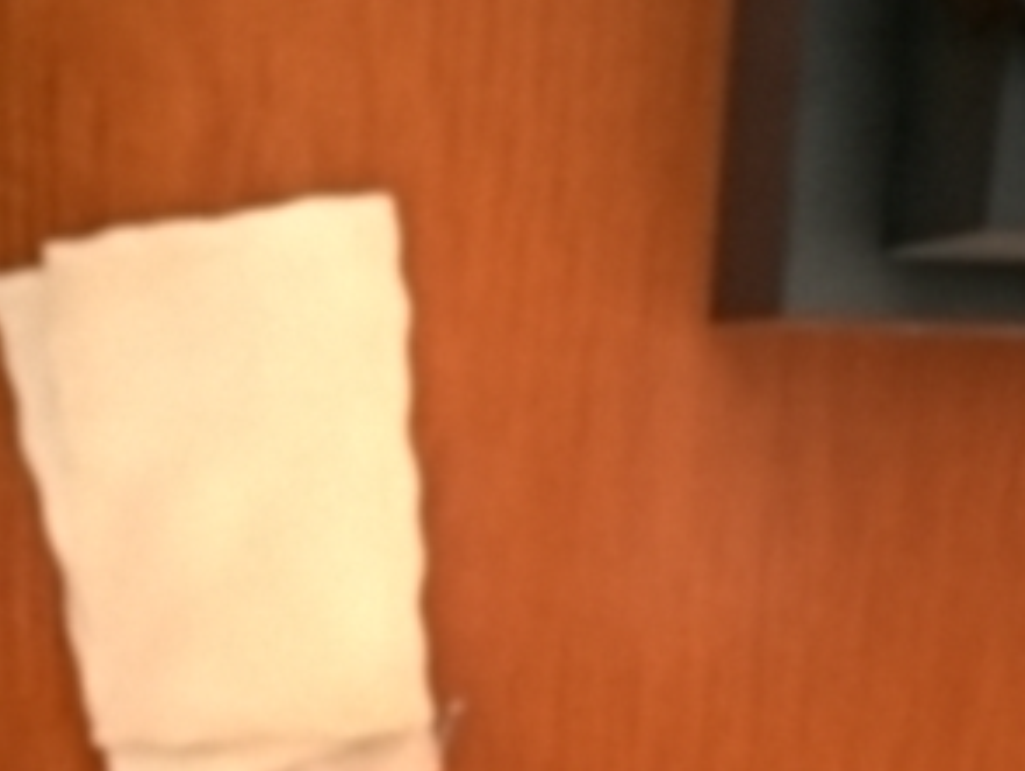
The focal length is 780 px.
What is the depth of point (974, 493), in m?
0.157
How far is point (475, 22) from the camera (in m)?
0.148
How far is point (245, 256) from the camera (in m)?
0.149
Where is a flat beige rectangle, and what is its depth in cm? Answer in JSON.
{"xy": [259, 629], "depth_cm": 15.9}
